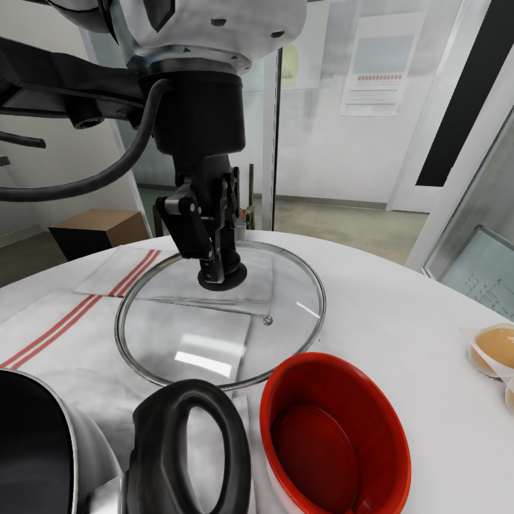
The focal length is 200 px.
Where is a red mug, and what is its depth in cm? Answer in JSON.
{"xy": [308, 457], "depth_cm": 17.3}
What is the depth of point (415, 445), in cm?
18.1
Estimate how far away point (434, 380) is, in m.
0.227
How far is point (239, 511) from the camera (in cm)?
8.0
